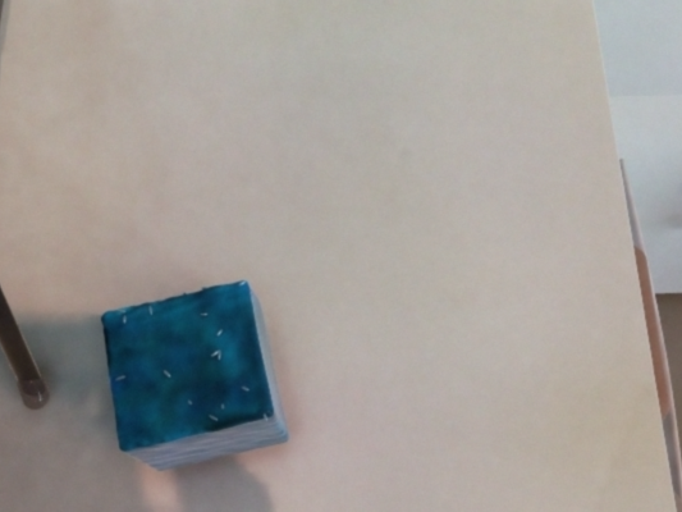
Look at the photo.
farther target (the blue cube at (x=200, y=353), point (x=627, y=256)):
Point (x=627, y=256).
depth to point (x=406, y=76):
431mm.
3D dist point (x=85, y=346) to the blue cube at (x=200, y=353):
92mm.
point (x=406, y=76) distance from point (x=662, y=13):
252mm.
more distant of point (x=205, y=19) / point (x=172, y=307):
Point (x=205, y=19).
sensor-to-point (x=97, y=243) distance:
402mm.
point (x=627, y=256)–point (x=205, y=19) distance:
253mm.
point (x=85, y=346) depth (from camera):
383mm.
